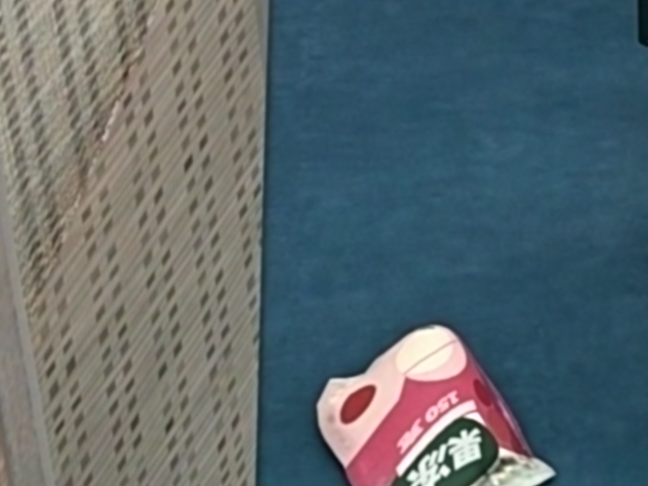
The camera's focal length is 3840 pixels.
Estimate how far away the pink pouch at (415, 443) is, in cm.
202.0
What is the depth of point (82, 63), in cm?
236.3
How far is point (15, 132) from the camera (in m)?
2.294
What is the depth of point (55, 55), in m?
2.324
